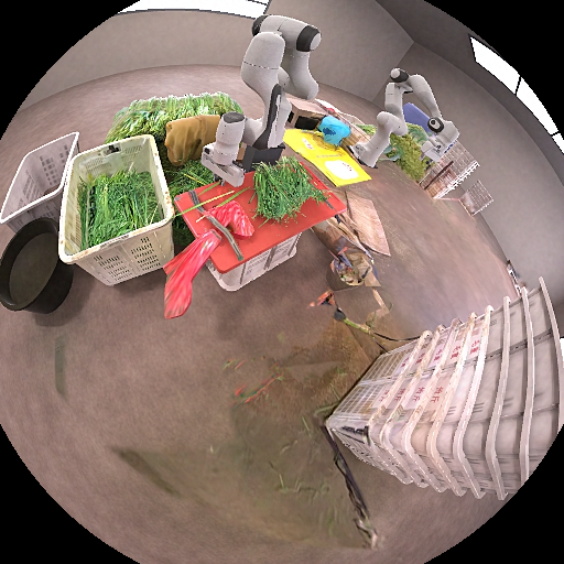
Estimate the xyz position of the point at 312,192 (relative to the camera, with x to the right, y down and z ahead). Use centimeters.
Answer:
(11.7, -34.7, 78.5)

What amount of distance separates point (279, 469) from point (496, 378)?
0.897m

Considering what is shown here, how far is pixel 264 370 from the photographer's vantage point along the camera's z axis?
0.898m

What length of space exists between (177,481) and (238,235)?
1016 mm

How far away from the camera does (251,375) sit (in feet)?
2.854

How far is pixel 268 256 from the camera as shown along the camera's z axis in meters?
1.009

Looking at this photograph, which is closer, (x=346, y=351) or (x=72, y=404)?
(x=72, y=404)

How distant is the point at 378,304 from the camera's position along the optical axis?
130.1cm

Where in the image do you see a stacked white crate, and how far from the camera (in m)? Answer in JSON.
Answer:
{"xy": [429, 418], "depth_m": 0.434}

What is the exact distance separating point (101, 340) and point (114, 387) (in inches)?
8.04

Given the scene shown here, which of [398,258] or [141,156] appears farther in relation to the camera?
[398,258]

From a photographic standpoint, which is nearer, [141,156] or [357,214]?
[141,156]

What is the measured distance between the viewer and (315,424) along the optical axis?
85.5 cm

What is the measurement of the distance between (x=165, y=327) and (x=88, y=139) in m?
1.873

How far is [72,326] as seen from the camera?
0.638 m

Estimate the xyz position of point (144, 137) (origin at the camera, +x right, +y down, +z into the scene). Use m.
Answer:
(-0.708, -0.748, 0.788)

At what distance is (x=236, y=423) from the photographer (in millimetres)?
755

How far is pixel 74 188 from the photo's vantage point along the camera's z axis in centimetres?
60.1

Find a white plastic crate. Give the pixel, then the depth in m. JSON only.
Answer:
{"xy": [137, 152], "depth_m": 0.838}
